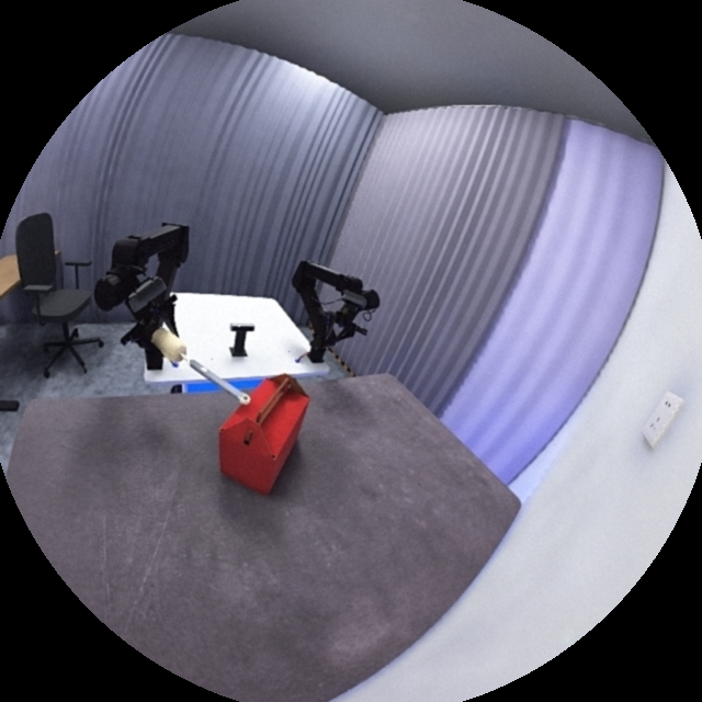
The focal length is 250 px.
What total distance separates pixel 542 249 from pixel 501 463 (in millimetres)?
1366

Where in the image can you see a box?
(272, 433)

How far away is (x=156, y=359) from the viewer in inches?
23.64

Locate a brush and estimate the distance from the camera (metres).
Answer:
(169, 350), 0.442 metres

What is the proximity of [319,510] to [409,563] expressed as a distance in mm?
235

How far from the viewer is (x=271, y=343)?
1003 millimetres

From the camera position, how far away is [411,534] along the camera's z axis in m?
0.472

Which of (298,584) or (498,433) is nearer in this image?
(298,584)

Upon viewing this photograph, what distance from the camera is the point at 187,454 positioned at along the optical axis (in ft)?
1.493

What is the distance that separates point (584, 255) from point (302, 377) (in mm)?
2282

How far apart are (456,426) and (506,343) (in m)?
0.672

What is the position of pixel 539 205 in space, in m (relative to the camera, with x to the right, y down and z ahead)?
(1.146, -0.885, 1.065)

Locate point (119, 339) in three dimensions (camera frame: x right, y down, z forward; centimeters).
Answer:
(-204.4, -10.1, 157.4)

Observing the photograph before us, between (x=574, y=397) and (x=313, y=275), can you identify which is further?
(x=574, y=397)

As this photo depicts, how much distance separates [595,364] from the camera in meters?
0.923

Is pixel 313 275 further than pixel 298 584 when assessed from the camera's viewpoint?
Yes

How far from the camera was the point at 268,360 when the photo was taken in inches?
35.29

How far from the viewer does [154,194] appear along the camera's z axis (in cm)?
136.8

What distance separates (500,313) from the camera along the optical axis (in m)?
1.396
